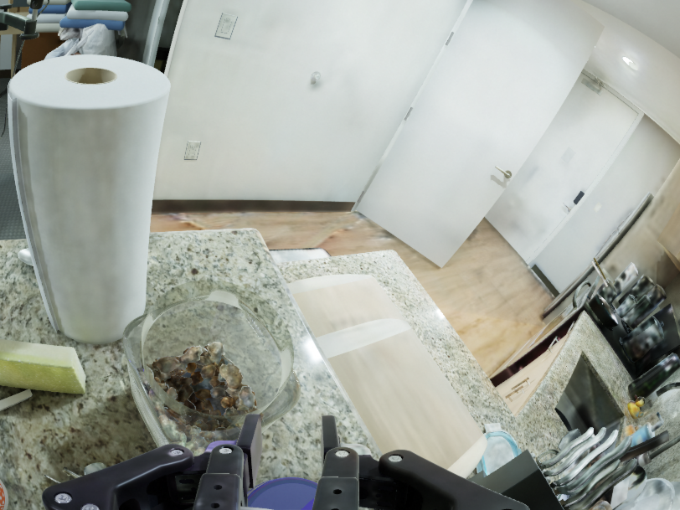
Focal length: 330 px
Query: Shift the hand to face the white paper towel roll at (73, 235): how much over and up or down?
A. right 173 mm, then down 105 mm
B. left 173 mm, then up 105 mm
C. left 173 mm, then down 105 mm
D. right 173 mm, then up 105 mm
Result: B
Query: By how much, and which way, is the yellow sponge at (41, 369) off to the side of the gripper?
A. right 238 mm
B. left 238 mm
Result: B
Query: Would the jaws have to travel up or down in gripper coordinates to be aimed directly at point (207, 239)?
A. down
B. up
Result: B
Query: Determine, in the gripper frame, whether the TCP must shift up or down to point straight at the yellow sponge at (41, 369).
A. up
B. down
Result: B
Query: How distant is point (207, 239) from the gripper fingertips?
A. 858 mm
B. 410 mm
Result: B
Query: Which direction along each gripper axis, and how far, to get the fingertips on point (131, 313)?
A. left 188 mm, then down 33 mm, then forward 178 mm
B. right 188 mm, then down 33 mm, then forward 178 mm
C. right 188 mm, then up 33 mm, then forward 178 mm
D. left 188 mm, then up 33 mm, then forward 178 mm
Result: D
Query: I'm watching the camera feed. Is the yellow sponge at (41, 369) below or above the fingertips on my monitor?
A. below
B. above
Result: B
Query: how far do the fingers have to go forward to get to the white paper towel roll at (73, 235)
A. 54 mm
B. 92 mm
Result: A
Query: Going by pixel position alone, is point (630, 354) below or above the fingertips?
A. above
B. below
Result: A
